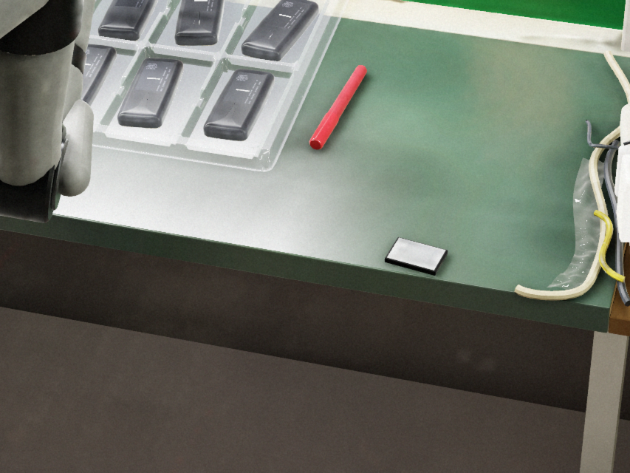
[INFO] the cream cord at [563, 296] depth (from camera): 168 cm
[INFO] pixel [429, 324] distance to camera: 271 cm
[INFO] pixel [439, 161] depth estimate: 185 cm
